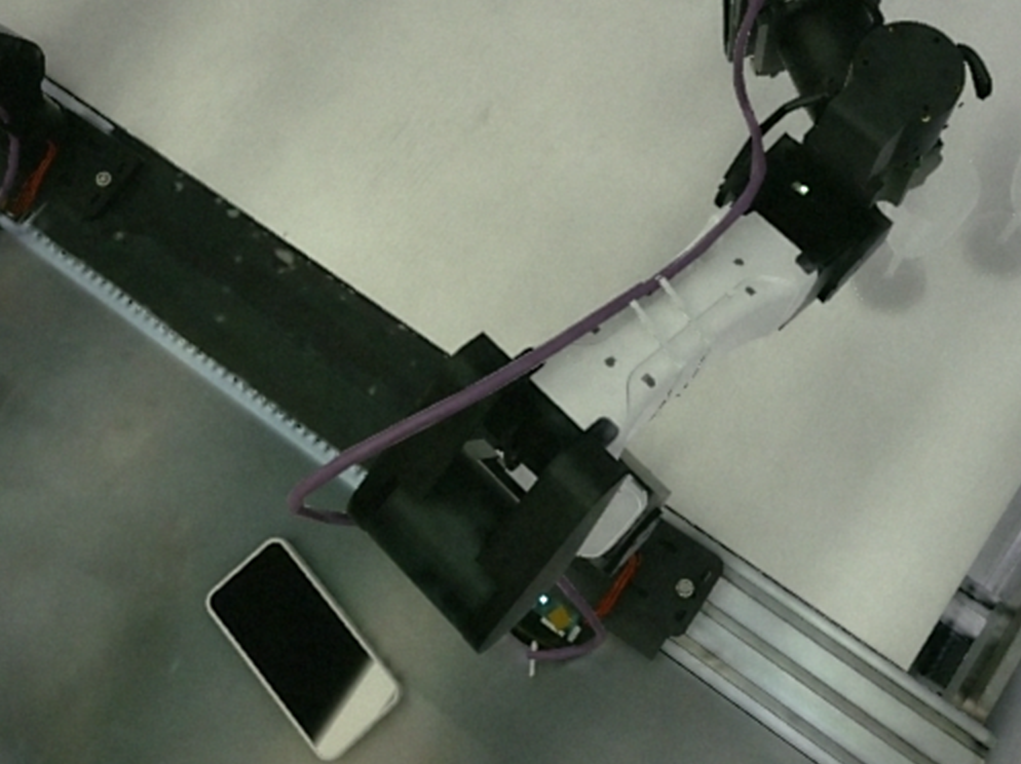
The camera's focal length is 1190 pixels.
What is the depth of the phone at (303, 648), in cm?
92.7
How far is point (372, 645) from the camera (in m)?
0.91
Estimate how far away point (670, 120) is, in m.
1.02
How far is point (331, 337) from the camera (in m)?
0.99
